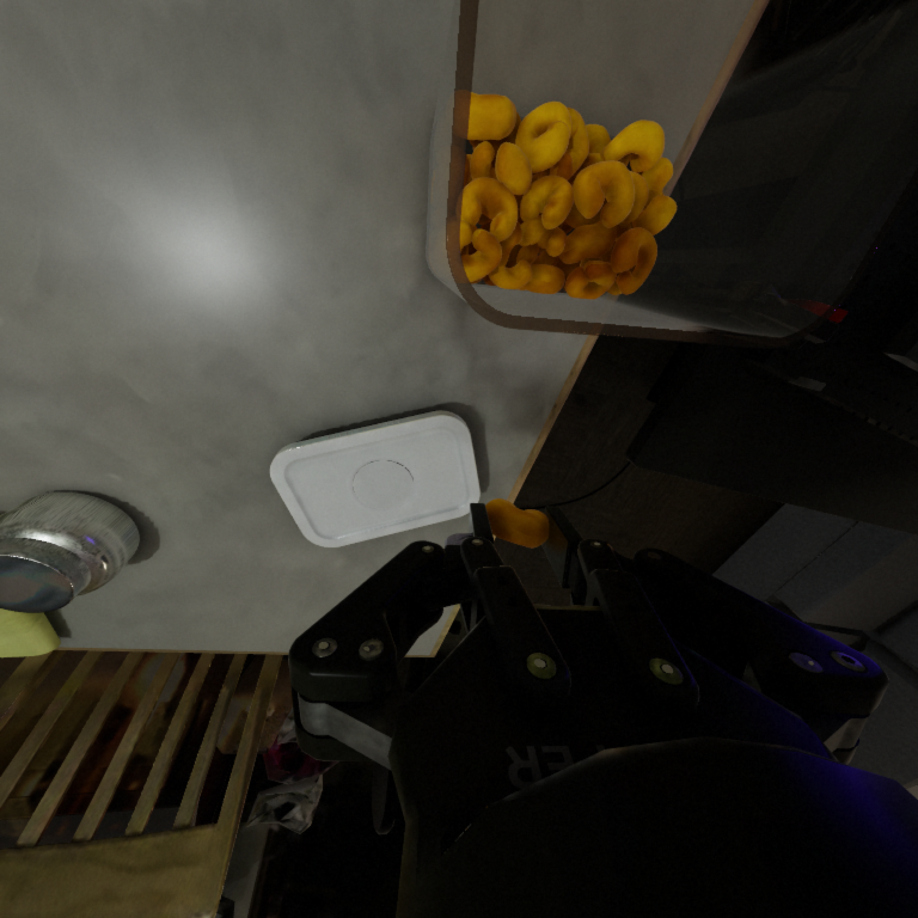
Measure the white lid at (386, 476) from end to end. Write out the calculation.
Real size ≈ 15.9 cm
Opposite edges: (284, 502), (474, 455)
Size in the image = √((474 − 284)² + (502 − 455)²) = 196 px
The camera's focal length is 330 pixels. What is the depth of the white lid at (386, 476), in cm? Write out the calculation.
Distance from the camera = focal length × real size ÷ size in the image = 330 × 15.9 ÷ 196 = 26.8 cm
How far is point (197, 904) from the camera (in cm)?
47.7
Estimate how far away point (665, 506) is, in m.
1.522
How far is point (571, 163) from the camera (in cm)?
18.7
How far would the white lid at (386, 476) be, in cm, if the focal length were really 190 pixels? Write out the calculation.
Distance from the camera = focal length × real size ÷ size in the image = 190 × 15.9 ÷ 196 = 15.4 cm
